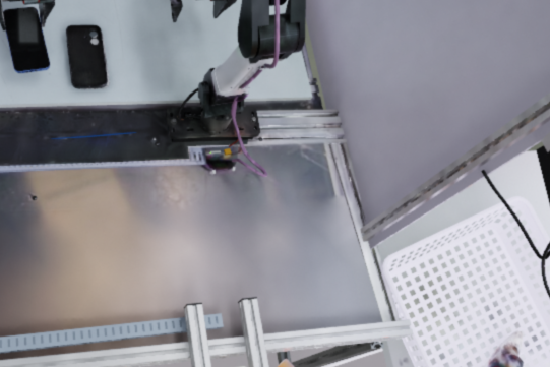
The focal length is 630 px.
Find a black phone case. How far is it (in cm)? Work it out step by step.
Position in the image: (81, 63)
Endpoints: (69, 58), (104, 54)
Apparent span = √((104 − 69)² + (58 − 54)²) = 35 px
True span ≈ 7.6 cm
Depth = focal length × true span ÷ apparent span = 630 × 7.6 ÷ 35 = 136.8 cm
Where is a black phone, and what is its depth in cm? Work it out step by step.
Position in the image: (18, 38)
Endpoints: (8, 43), (43, 36)
Apparent span = √((43 − 8)² + (43 − 36)²) = 36 px
True span ≈ 7.2 cm
Depth = focal length × true span ÷ apparent span = 630 × 7.2 ÷ 36 = 126.0 cm
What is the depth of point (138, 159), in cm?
131.6
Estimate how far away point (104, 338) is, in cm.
114.5
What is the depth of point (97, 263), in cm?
122.1
